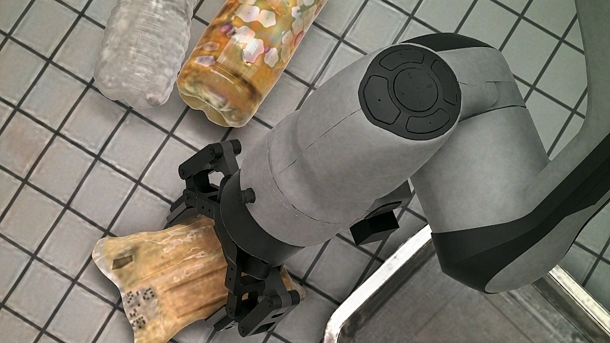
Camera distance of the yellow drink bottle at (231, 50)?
approx. 1.72 meters
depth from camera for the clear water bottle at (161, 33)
approx. 1.73 meters
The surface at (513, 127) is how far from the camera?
approx. 1.53 meters
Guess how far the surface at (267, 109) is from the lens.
approx. 1.78 meters
